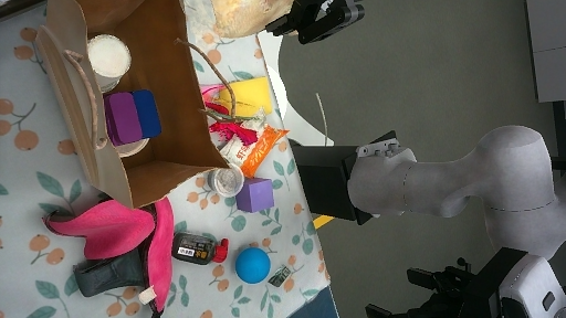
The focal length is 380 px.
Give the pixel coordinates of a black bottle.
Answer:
(189,246)

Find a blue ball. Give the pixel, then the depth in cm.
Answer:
(259,268), 66.9 cm

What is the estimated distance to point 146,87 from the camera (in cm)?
54.9

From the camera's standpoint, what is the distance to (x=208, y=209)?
676mm

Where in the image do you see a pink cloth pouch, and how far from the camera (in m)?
(122,263), 0.549 m

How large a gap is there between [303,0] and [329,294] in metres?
0.711

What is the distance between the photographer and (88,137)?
19.21 inches

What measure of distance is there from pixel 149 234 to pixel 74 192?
125 millimetres

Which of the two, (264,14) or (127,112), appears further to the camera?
(127,112)

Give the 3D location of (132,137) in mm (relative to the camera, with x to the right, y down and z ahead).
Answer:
(-177, -25, 450)

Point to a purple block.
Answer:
(250, 195)

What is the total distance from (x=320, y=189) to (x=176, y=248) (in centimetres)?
44.8

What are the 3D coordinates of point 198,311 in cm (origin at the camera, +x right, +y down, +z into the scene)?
(-14.8, 26.7, 66.8)

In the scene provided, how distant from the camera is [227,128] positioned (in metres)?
0.634

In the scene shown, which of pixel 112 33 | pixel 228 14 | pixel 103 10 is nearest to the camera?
pixel 228 14

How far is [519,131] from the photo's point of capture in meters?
0.621

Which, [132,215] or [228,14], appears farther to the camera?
[132,215]

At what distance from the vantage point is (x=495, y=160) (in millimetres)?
627

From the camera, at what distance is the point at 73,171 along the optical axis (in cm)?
54.4

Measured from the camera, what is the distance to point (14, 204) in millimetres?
503

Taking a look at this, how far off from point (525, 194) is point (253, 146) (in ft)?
1.501
